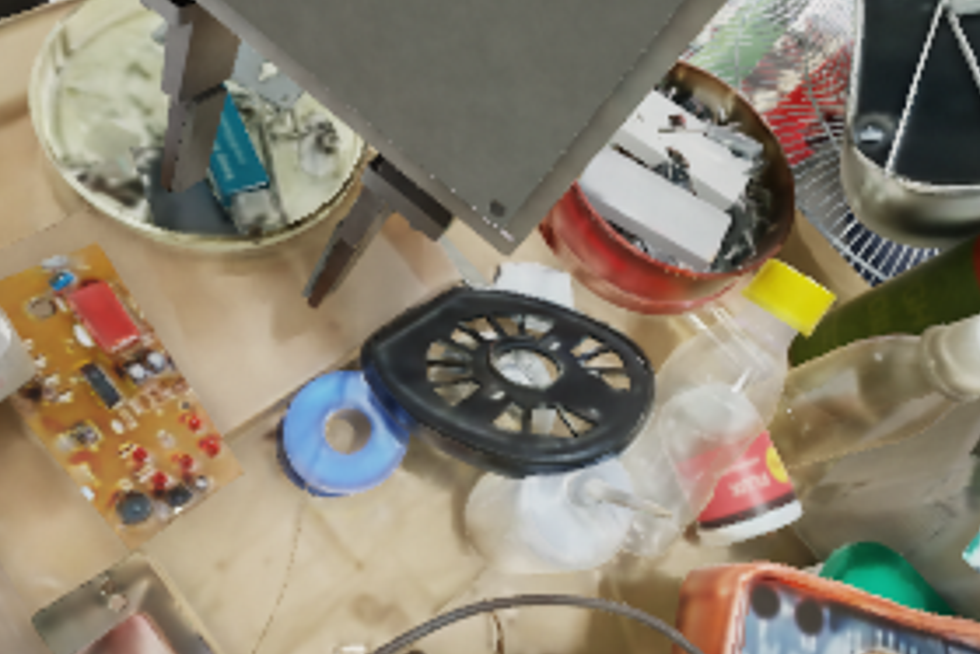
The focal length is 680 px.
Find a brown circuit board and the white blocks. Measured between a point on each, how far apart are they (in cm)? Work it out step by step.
Brown circuit board: at (120, 466), depth ≈ 26.3 cm
White blocks: at (719, 176), depth ≈ 39.6 cm
Gap in the image plane ≈ 31.3 cm
Depth gap = 39.6 - 26.3 = 13.3 cm
Straight-line distance = √(gap in the image plane² + depth gap²) = √(31.3² + 13.3²) = 34.0 cm
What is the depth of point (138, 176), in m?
0.305
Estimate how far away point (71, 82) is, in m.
0.312
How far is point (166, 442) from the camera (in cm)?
27.1
